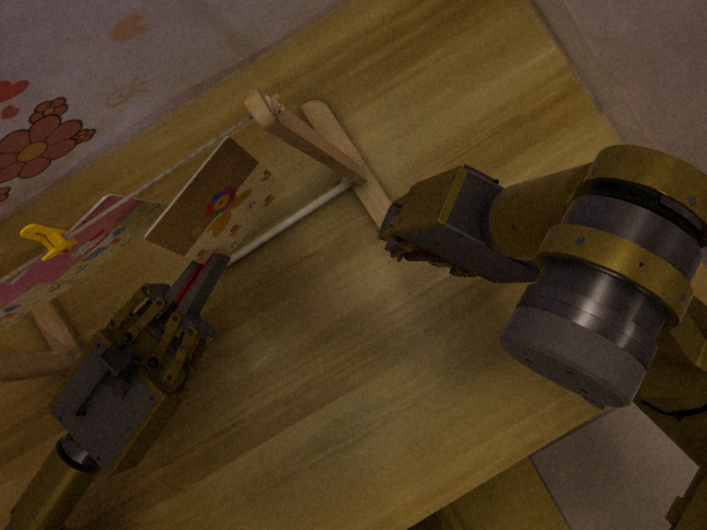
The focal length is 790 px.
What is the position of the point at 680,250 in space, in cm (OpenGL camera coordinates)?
(13.8, 0.6, -33.5)

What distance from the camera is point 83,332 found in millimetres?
1003

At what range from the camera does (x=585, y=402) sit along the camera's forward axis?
0.961 m

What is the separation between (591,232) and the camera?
0.337m

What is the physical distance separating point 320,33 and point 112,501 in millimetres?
645

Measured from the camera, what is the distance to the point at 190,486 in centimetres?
98.6

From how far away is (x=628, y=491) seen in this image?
167.1 centimetres

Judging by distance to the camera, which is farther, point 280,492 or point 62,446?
point 280,492

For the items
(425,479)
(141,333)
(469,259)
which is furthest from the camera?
(425,479)

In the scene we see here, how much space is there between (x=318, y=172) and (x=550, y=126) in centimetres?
29.4

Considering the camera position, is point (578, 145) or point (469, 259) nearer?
point (469, 259)

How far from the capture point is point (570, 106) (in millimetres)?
977

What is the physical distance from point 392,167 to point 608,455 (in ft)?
3.268

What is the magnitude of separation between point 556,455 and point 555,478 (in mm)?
49

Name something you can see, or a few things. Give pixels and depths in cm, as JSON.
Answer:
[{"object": "wooden drying rack", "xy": [334, 154], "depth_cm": 76.6}, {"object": "yellow clothes clip", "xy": [56, 246], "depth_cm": 54.2}]

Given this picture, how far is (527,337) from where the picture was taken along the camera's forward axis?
1.099 feet

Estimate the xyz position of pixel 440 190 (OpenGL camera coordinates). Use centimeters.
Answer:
(5.7, 4.9, -51.7)

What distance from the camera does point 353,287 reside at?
0.984 metres
